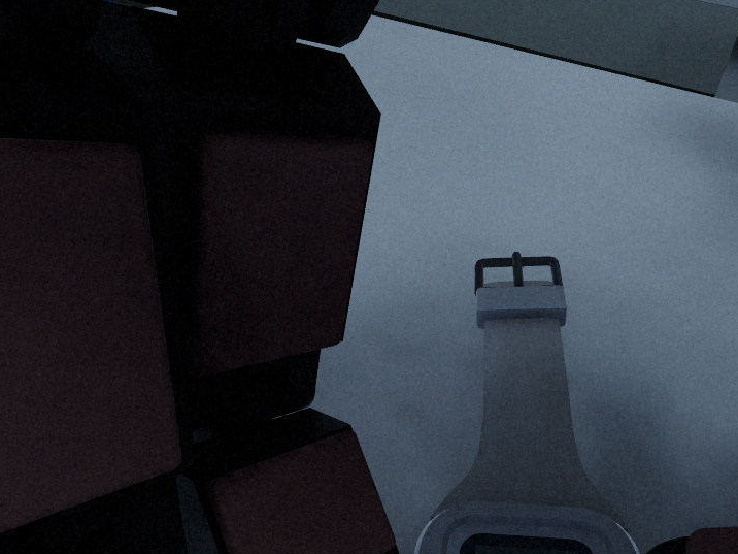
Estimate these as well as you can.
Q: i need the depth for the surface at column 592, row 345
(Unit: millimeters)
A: ~199 mm
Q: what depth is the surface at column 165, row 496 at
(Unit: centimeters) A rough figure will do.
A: ~7 cm
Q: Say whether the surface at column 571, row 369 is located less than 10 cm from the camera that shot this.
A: no
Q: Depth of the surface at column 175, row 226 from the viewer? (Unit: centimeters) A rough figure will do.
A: ~7 cm
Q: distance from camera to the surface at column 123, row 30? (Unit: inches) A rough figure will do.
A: ~3 in
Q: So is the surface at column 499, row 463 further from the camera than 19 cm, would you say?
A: no
